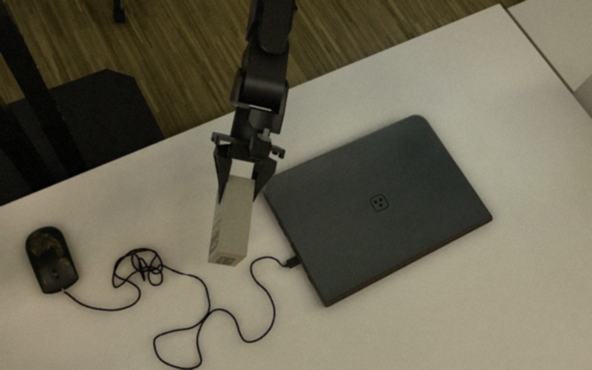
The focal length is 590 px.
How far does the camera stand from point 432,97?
116.5 centimetres

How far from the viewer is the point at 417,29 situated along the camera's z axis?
2293 millimetres

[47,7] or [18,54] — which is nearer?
[18,54]

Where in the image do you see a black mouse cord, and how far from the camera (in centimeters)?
(142,274), 93.4 centimeters

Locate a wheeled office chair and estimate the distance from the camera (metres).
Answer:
(119, 18), 2.108 metres

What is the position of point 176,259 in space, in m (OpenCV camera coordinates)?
(-0.198, 0.123, 0.977)

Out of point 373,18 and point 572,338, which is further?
point 373,18

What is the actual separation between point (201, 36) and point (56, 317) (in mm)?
1456

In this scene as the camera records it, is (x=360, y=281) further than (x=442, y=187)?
No

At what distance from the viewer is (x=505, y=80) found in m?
1.20

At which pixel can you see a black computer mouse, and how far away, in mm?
[60, 268], 923 mm

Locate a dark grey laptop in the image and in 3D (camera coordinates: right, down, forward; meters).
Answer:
(332, 228), at (0.063, 0.074, 1.006)

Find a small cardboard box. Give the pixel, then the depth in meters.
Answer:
(239, 190), 0.849 meters

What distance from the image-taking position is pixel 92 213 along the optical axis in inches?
39.04

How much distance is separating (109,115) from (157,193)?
797mm

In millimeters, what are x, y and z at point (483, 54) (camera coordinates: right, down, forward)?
(390, -272, 1224)

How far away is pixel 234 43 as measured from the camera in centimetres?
216.8

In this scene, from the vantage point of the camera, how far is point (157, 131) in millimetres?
1719

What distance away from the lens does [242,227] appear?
831mm

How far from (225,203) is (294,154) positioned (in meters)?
0.28

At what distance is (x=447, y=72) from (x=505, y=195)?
0.28 meters

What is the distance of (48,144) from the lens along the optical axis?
166.3cm
